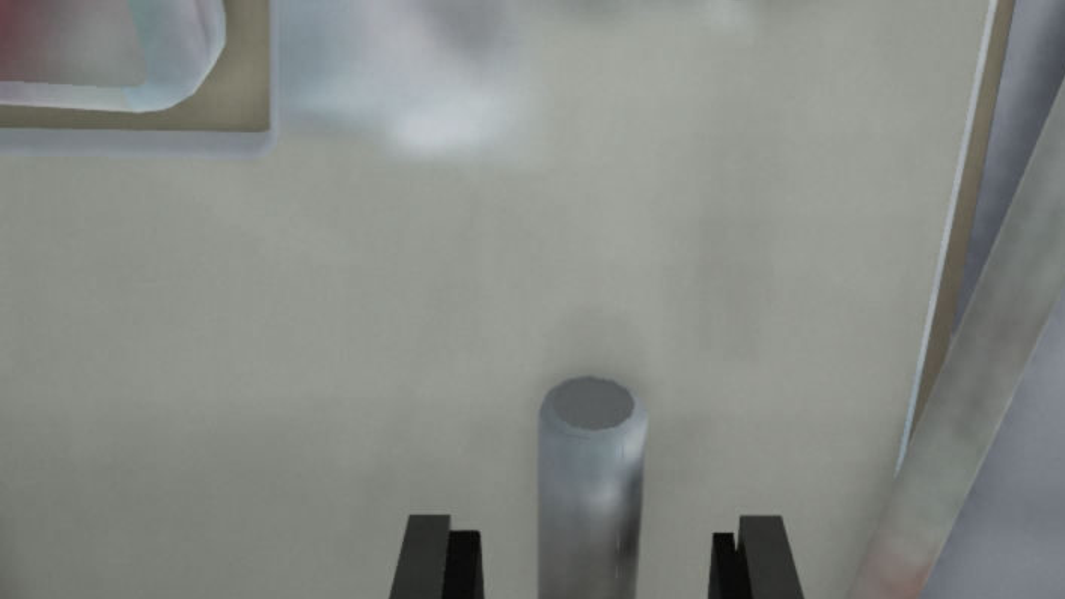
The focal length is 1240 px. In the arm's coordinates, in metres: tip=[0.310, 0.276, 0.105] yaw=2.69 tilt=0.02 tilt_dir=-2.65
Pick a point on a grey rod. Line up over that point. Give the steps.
Grey rod: pixel (1022, 294)
Going straight down, the gripper lands at: (592, 503)
Gap right in the image ≈ 0.043 m
Gap up in the image ≈ 0.023 m
Image right, in the arm's axes = (cos(yaw), sin(yaw)) = (cos(2.69), sin(2.69)) = (-0.900, 0.436)
Image up, in the arm's axes = (-sin(yaw), cos(yaw)) = (-0.436, -0.900)
Move = gap right * image right + gap up * image up = 0.043 * (-0.900, 0.436) + 0.023 * (-0.436, -0.900) = (-0.049, -0.002) m
Target = tip + move = (0.310, 0.276) + (-0.049, -0.002) = (0.261, 0.274) m
Length of the move = sqrt((-0.049)^2 + (-0.002)^2) = 0.049 m
Lined up to begin with (within 0.02 m)? 0.049 >= 0.02, so no
